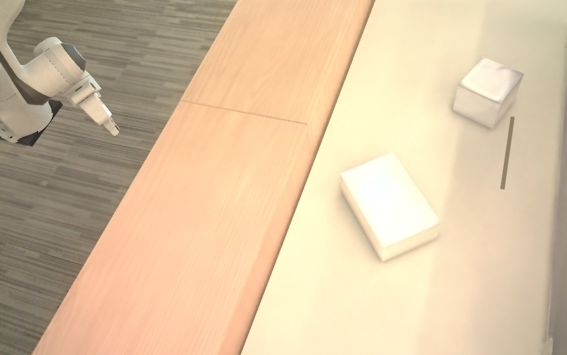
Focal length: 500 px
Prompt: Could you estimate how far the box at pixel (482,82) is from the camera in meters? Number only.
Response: 1.44

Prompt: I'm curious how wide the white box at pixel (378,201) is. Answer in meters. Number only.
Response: 0.18

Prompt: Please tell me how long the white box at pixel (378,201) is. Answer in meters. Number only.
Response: 0.26

